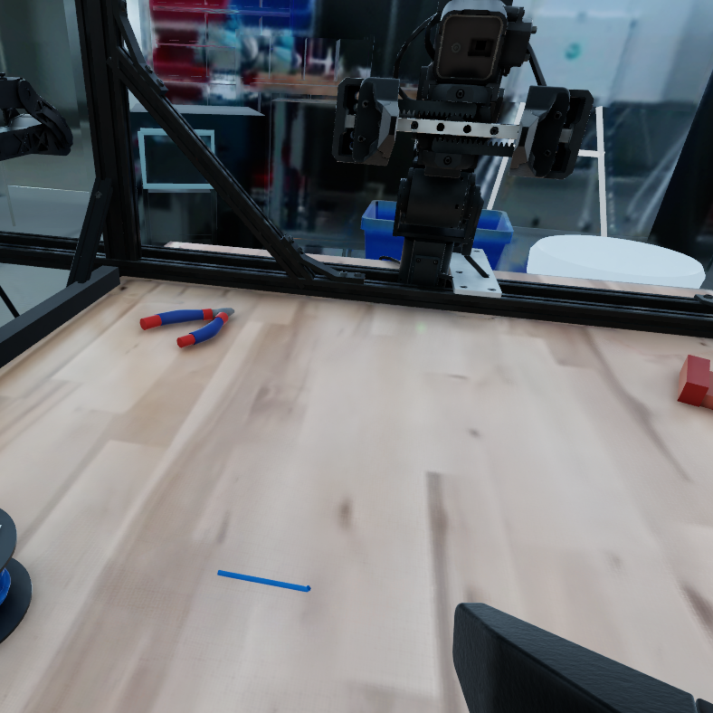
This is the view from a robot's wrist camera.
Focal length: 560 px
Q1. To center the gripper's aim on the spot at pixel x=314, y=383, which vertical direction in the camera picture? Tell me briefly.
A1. Up.

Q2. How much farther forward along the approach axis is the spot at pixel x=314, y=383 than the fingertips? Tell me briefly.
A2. Approximately 15.2 inches.

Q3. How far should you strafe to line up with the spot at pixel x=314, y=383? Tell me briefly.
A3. Estimate: 1.8 inches to the right.

